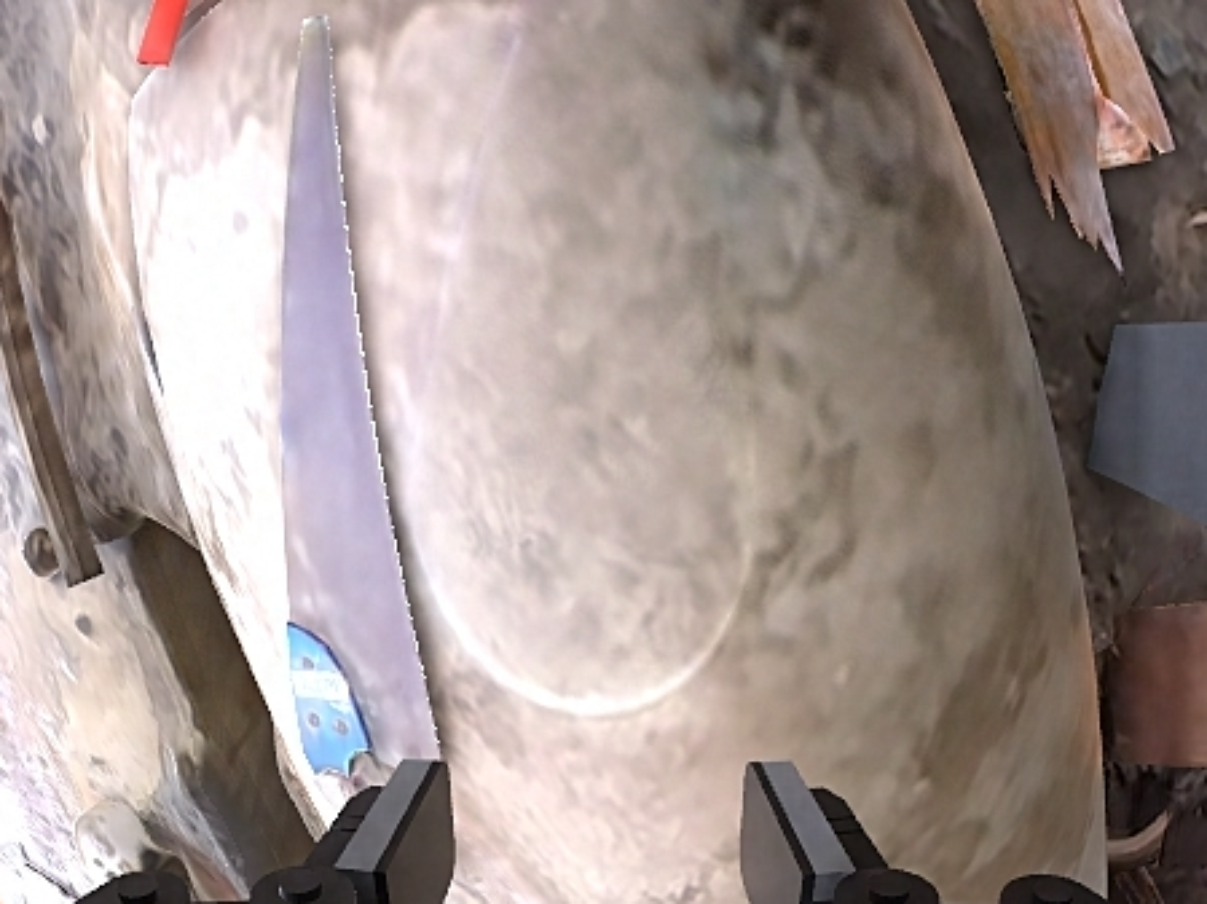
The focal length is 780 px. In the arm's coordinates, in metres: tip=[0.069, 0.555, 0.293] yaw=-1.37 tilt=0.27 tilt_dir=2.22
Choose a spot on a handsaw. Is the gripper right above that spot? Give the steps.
Handsaw: pixel (331, 578)
Spot straight below the gripper: (734, 504)
Gap right in the picture: about -0.200 m
Gap up in the picture: about -0.043 m
Picture right, in the arm's axes = (cos(yaw), sin(yaw)) = (cos(-1.37), sin(-1.37)) = (0.199, -0.980)
Picture up, in the arm's axes = (-sin(yaw), cos(yaw)) = (0.980, 0.199)
Move = gap right * picture right + gap up * picture up = -0.200 * (0.199, -0.980) + (-0.043) * (0.980, 0.199) = (-0.082, 0.187) m
New position = tip + move = (0.069, 0.555) + (-0.082, 0.187) = (-0.013, 0.742) m
Length of the move = sqrt((-0.082)^2 + 0.187^2) = 0.204 m
Lined up (within 0.02 m)? 0.204 >= 0.02, so no
